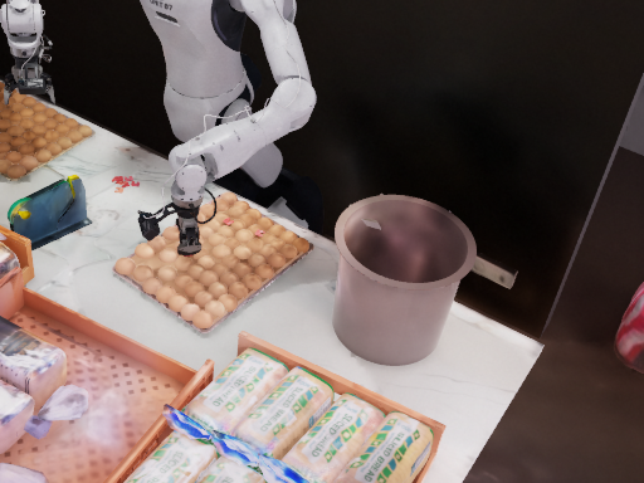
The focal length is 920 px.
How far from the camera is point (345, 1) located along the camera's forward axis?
2997mm

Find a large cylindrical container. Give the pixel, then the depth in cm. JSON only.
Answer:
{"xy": [385, 288], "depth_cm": 202.2}

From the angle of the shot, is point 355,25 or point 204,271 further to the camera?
point 355,25

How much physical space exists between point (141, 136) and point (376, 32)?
132.9 cm

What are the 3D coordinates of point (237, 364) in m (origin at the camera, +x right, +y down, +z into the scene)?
(-0.186, 0.268, 2.006)

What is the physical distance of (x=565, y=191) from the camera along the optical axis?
115.29 inches

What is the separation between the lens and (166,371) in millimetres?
2078

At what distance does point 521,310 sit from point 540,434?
48.7cm

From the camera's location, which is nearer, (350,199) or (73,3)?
(350,199)

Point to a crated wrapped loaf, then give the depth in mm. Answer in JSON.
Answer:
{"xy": [338, 424], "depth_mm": 1906}

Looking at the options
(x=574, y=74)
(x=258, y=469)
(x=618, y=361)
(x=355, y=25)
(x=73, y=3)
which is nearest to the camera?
(x=258, y=469)

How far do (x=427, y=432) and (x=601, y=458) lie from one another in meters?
1.266

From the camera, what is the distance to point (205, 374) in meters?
1.965

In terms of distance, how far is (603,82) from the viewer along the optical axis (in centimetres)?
266.8

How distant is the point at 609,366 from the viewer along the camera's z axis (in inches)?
127.67

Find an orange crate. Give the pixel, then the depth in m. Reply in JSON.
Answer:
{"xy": [391, 405], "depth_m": 1.950}

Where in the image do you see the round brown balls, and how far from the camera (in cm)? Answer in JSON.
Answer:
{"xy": [238, 268], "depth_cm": 234.3}

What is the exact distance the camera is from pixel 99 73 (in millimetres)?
3829

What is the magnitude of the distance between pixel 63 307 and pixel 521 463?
60.49 inches

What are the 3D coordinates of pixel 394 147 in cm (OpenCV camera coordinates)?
(25.2, -32.7, 320.4)

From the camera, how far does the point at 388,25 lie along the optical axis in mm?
2958
